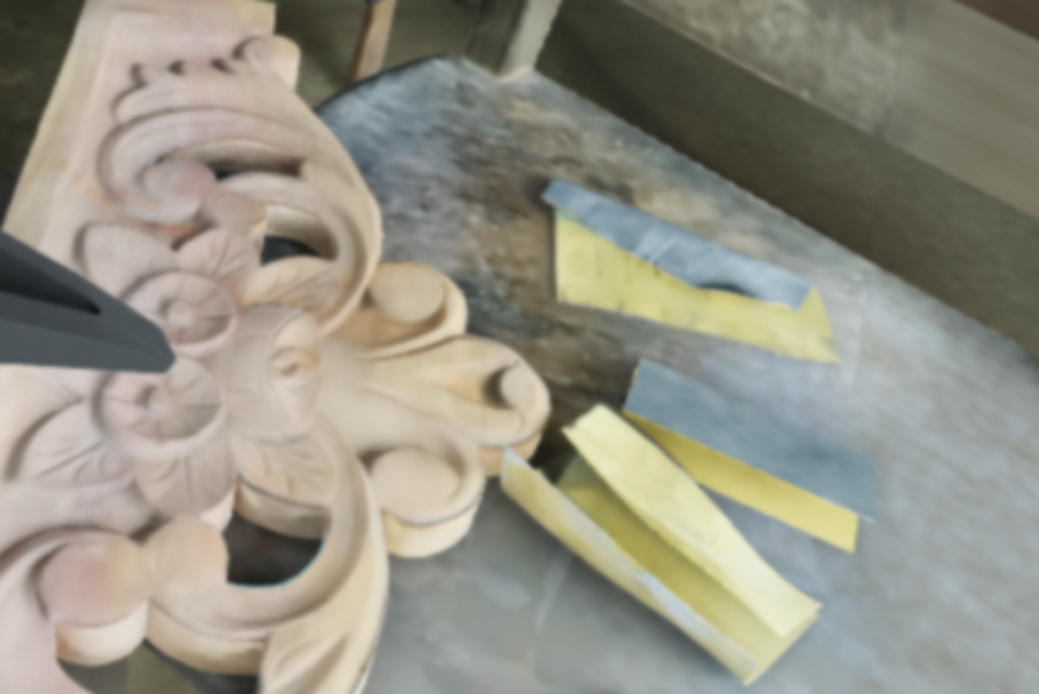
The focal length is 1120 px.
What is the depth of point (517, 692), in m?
0.403
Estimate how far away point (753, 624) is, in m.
0.438
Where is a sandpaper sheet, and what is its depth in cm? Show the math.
Location: (680, 246)
Endpoints: (541, 196), (802, 304)
Size in pixels = sqrt((802 - 541)**2 + (304 - 196)**2) = 282 px
Actual size ~ 14.8 cm
Distance from the camera = focal length * actual size / size in pixels = 1120 * 14.8 / 282 = 58.8 cm
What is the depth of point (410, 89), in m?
0.673
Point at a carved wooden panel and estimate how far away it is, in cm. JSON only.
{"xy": [123, 494], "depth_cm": 40.9}
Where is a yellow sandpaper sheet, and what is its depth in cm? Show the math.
Location: (726, 317)
Endpoints: (554, 255), (834, 339)
Size in pixels = sqrt((834 - 554)**2 + (339 - 255)**2) = 292 px
Actual size ~ 14.9 cm
Distance from the camera = focal length * actual size / size in pixels = 1120 * 14.9 / 292 = 57.2 cm
